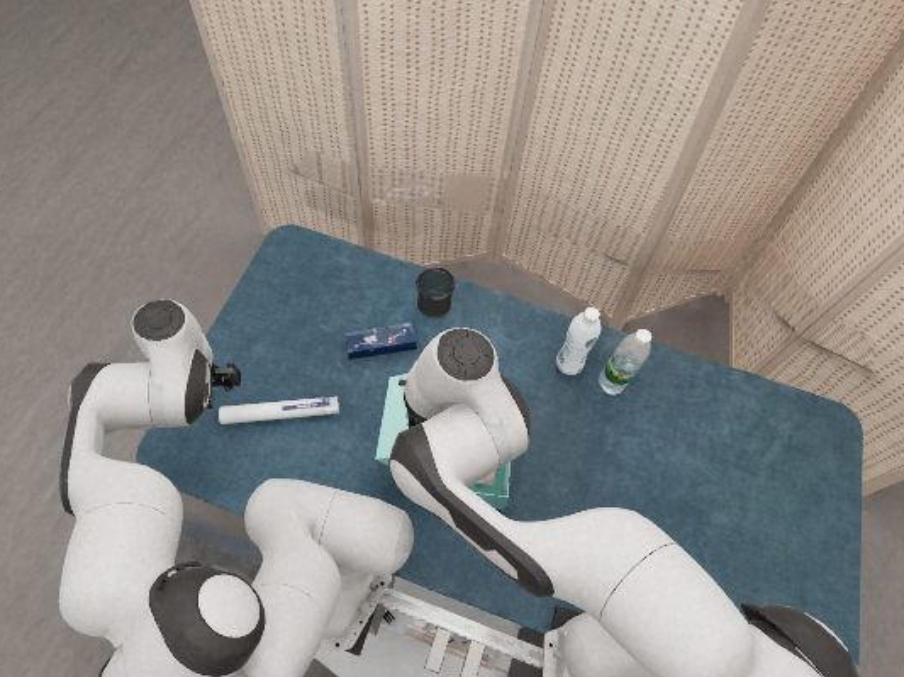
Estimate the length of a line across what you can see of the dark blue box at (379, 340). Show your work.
Real size ≈ 15.6 cm
Edges: (346, 346), (413, 335)
Size in the image = √((413 - 346)² + (346 - 335)²) = 68 px
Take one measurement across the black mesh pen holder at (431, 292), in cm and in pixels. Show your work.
Real size ≈ 12.0 cm
Edges: (435, 266), (435, 317)
Size in the image = 317 - 266 = 51 px
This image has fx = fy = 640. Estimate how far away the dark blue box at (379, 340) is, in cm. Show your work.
Distance = focal length · real size / size in the image = 640 · 15.6 / 68 = 146.8 cm
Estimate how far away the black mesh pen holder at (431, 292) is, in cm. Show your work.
Distance = focal length · real size / size in the image = 640 · 12.0 / 51 = 150.6 cm
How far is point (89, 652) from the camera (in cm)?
181.9
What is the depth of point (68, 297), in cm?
236.1
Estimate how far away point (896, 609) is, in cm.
202.2
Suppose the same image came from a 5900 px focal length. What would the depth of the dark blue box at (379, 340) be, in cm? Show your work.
Distance = focal length · real size / size in the image = 5900 · 15.6 / 68 = 1353.5 cm
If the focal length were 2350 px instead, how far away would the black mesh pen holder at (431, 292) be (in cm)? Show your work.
Distance = focal length · real size / size in the image = 2350 · 12.0 / 51 = 552.9 cm
